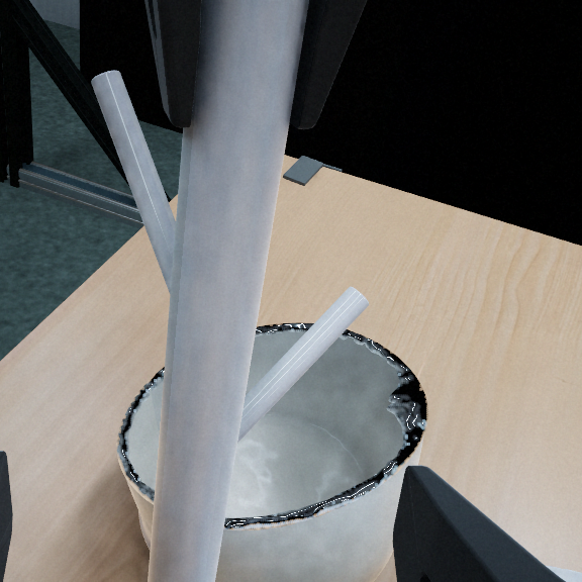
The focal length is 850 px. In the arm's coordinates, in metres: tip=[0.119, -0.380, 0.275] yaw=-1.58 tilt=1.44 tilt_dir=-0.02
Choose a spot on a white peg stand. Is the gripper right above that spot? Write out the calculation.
White peg stand: at (184, 549)
Going straight down, the gripper lands: below the image
Gap right in the image ≈ 0.001 m
Gap up in the image ≈ 0.063 m
Image right, in the arm's axes = (cos(yaw), sin(yaw)) = (cos(-1.58), sin(-1.58)) = (-0.009, -1.000)
Image up, in the arm's axes = (-sin(yaw), cos(yaw)) = (1.000, -0.009)
Move = gap right * image right + gap up * image up = 0.001 * (-0.009, -1.000) + 0.063 * (1.000, -0.009) = (0.063, -0.002) m
Target = tip + move = (0.119, -0.380) + (0.063, -0.002) = (0.182, -0.382) m
Length of the move = sqrt(0.063^2 + (-0.002)^2) = 0.063 m
Lined up (within 0.02 m)? 0.063 >= 0.02, so no
